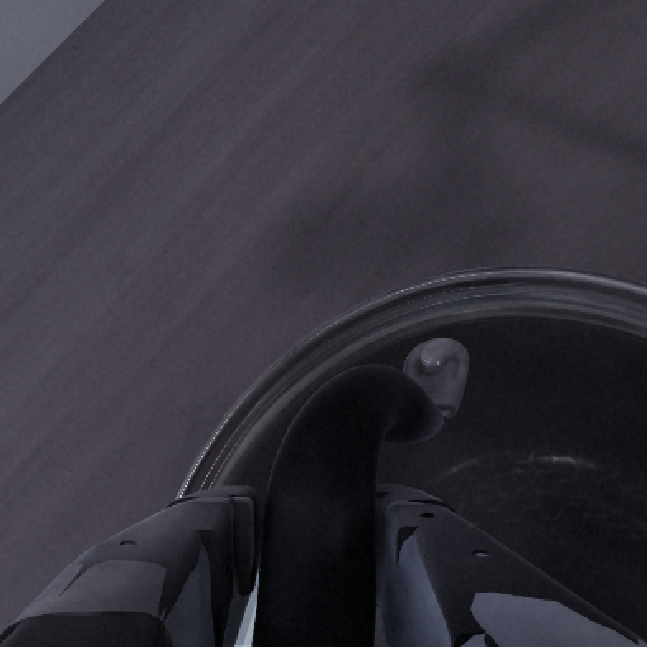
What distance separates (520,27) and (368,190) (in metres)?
0.108

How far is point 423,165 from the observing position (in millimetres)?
307

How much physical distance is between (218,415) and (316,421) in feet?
0.679

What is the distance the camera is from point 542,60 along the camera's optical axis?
0.305m

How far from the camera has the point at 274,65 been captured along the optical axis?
0.386 m

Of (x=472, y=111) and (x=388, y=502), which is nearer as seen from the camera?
(x=388, y=502)

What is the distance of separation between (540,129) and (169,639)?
272mm

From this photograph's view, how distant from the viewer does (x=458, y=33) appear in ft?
1.100

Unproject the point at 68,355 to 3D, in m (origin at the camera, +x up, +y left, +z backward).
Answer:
(-0.015, 0.127, -0.348)

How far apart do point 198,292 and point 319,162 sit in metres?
0.086

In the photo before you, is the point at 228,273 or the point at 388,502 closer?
the point at 388,502

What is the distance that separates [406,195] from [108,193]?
0.615 ft

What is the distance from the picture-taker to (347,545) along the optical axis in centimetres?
8.2

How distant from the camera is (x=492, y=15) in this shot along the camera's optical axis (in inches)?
13.02

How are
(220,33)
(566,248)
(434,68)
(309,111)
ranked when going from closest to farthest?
(566,248) < (434,68) < (309,111) < (220,33)

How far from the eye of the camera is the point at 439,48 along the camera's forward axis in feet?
1.102

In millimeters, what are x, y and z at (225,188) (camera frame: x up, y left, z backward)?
(70, 51, -355)

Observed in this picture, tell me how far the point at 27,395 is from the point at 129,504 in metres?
0.095

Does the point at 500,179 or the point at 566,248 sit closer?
the point at 566,248

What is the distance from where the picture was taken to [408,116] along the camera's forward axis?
324 mm

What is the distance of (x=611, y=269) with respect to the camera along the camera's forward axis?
0.818 ft

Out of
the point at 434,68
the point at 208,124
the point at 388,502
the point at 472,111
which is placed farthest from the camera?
the point at 208,124

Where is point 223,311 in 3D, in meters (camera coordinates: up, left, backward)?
(0.006, 0.046, -0.318)
